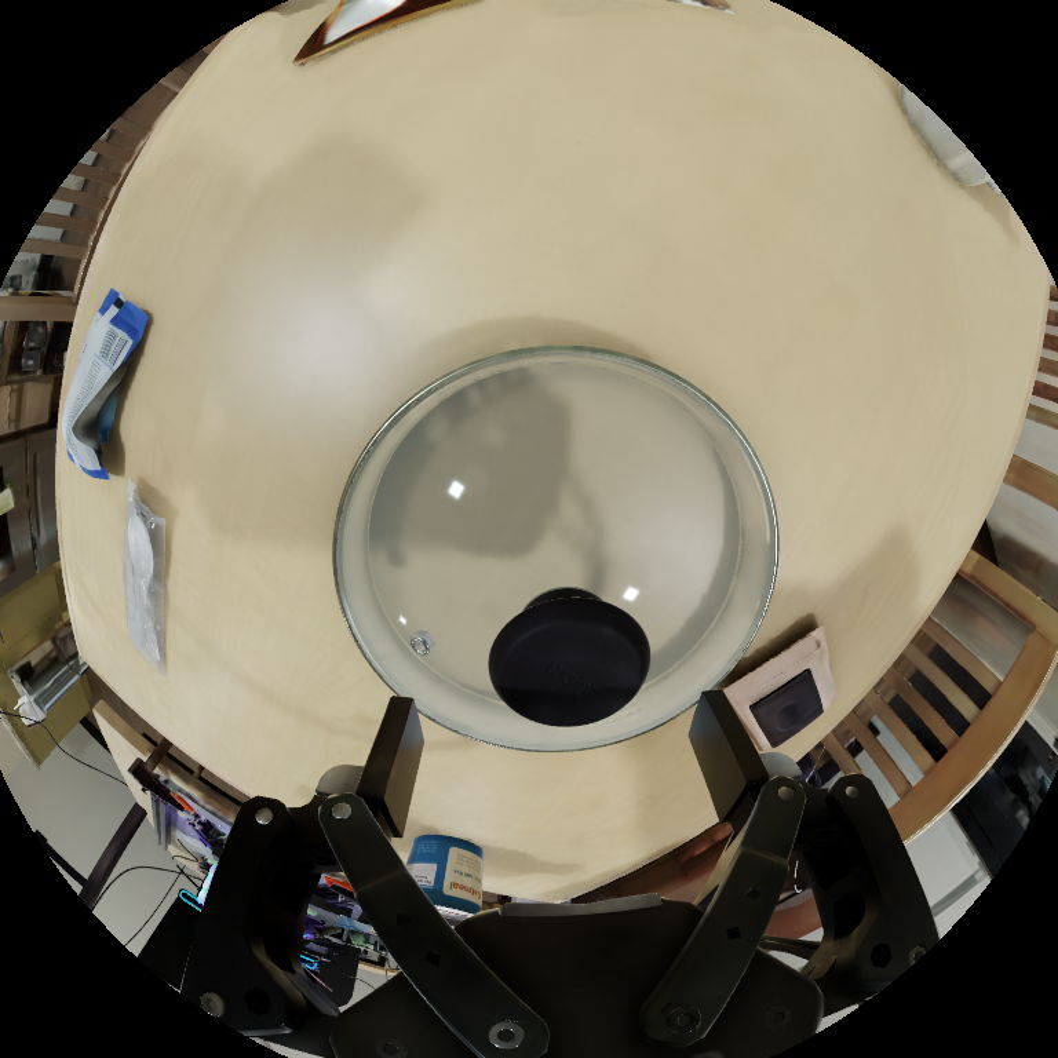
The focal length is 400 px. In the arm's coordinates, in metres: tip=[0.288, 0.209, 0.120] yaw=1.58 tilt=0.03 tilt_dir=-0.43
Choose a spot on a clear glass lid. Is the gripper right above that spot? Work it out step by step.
Clear glass lid: pixel (561, 471)
Spot straight below the gripper: (555, 644)
Error right in the image: about 0.001 m
Error up in the image: about 0.066 m
Image right, in the arm's axes = (cos(yaw), sin(yaw)) = (cos(1.58), sin(1.58)) = (-0.009, 1.000)
Image up, in the arm's axes = (-sin(yaw), cos(yaw)) = (-1.000, -0.009)
Move = error right * image right + error up * image up = 0.001 * (-0.009, 1.000) + 0.066 * (-1.000, -0.009) = (-0.066, 0.000) m
Target = tip + move = (0.288, 0.209) + (-0.066, 0.000) = (0.222, 0.209) m
Length of the move = sqrt((-0.066)^2 + 0.000^2) = 0.066 m
Lined up (within 0.02 m)? 0.066 >= 0.02, so no
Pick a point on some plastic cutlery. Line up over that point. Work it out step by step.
Plastic cutlery: pixel (139, 616)
Spot straight below the gripper: (555, 644)
Error right in the image: about -0.327 m
Error up in the image: about -0.046 m (measured parallel to the ground, though from here the point appears above the landing spot)
Image right, in the arm's axes = (cos(yaw), sin(yaw)) = (cos(1.58), sin(1.58)) = (-0.009, 1.000)
Image up, in the arm's axes = (-sin(yaw), cos(yaw)) = (-1.000, -0.009)
Move = error right * image right + error up * image up = -0.327 * (-0.009, 1.000) + (-0.046) * (-1.000, -0.009) = (0.049, -0.327) m
Target = tip + move = (0.288, 0.209) + (0.049, -0.327) = (0.337, -0.118) m
Length of the move = sqrt(0.049^2 + (-0.327)^2) = 0.331 m
Lined up already (within 0.02 m)? 0.331 >= 0.02, so no
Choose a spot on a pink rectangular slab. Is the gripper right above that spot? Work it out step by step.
Pink rectangular slab: pixel (792, 690)
Spot straight below the gripper: (555, 644)
Error right in the image: about 0.167 m
Error up in the image: about -0.084 m
Image right, in the arm's axes = (cos(yaw), sin(yaw)) = (cos(1.58), sin(1.58)) = (-0.009, 1.000)
Image up, in the arm's axes = (-sin(yaw), cos(yaw)) = (-1.000, -0.009)
Move = error right * image right + error up * image up = 0.167 * (-0.009, 1.000) + (-0.084) * (-1.000, -0.009) = (0.082, 0.168) m
Target = tip + move = (0.288, 0.209) + (0.082, 0.168) = (0.370, 0.377) m
Length of the move = sqrt(0.082^2 + 0.168^2) = 0.187 m
Lined up (within 0.02 m)? 0.187 >= 0.02, so no
